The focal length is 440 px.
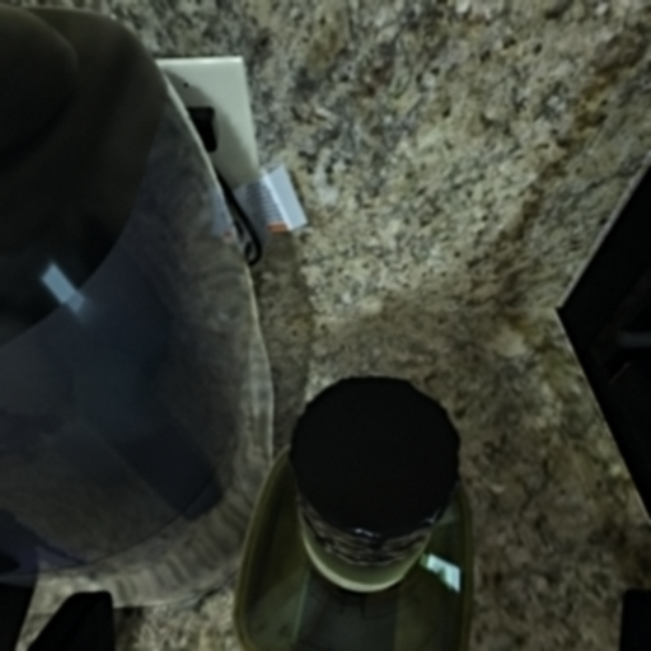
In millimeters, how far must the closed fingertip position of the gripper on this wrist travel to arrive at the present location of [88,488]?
113

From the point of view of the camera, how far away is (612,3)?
25.9cm

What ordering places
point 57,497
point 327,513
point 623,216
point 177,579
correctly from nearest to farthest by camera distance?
point 327,513 → point 57,497 → point 177,579 → point 623,216

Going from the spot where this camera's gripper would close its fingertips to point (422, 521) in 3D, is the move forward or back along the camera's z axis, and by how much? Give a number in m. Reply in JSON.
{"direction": "back", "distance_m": 0.019}

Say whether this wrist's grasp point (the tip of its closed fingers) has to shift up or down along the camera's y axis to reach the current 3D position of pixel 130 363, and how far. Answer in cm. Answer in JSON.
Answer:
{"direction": "up", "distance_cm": 4.1}

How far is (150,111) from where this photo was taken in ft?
0.58

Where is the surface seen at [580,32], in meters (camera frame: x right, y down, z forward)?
(0.157, -0.180, 0.271)

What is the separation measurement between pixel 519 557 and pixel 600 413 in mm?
160

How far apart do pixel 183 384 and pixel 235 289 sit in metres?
0.09

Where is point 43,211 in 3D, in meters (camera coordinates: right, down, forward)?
(-0.076, -0.031, 0.119)

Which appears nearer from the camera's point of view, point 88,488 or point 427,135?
point 88,488

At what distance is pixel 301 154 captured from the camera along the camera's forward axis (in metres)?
0.33

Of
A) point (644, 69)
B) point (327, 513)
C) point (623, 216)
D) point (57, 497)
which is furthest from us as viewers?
point (623, 216)

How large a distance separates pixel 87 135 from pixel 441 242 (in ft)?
1.06

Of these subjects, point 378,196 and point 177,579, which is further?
point 378,196

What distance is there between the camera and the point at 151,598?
0.28 m

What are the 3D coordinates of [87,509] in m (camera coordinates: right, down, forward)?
(-0.088, 0.068, 0.162)

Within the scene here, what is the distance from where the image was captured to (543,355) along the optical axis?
44.9 centimetres

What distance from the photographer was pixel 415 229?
391mm

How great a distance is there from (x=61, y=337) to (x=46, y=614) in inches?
12.40

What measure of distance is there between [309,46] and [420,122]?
0.301 ft

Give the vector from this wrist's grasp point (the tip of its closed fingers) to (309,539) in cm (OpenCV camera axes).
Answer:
(-1.1, -0.6, 0.8)

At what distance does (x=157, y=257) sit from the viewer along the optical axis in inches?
6.18

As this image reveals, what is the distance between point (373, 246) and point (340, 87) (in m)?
0.14

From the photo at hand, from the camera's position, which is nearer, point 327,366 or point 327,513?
point 327,513

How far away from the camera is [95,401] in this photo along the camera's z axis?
0.456ft

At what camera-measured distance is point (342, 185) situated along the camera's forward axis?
0.35m
